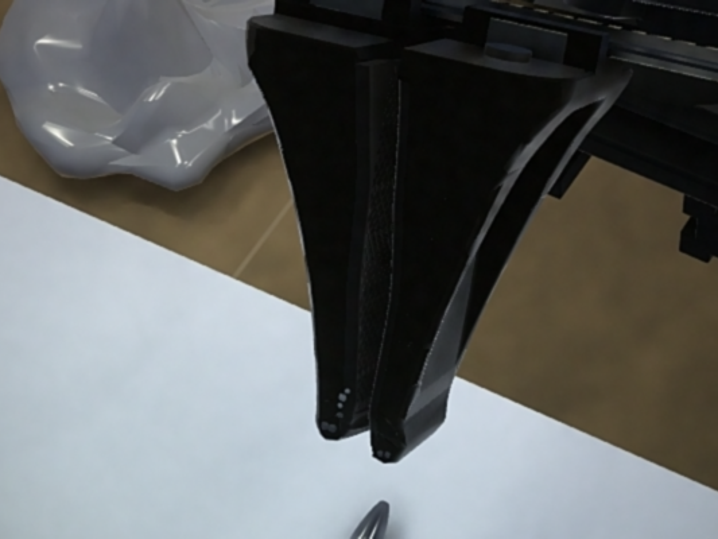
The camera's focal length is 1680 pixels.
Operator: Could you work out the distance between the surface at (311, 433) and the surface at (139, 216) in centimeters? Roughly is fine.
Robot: 104 centimetres
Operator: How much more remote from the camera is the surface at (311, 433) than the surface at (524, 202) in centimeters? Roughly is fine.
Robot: 20 centimetres
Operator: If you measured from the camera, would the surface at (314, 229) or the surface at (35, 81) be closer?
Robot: the surface at (314, 229)
